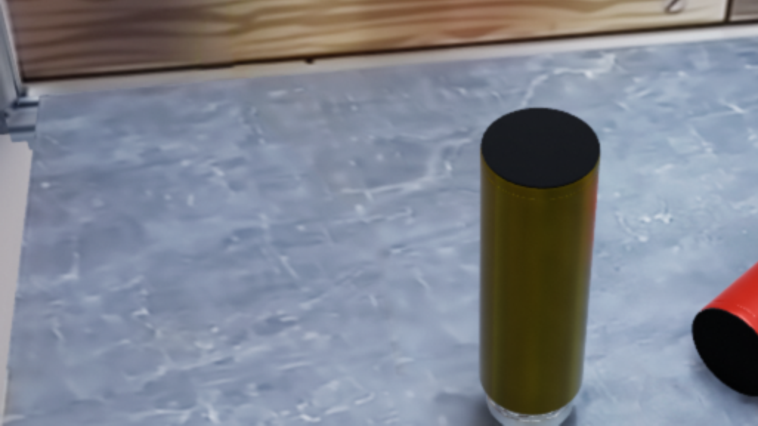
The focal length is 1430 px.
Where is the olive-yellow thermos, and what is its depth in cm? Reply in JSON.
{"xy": [535, 246], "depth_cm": 78.3}
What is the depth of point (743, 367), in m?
0.91
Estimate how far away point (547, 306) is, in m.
0.81
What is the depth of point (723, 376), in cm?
92.9
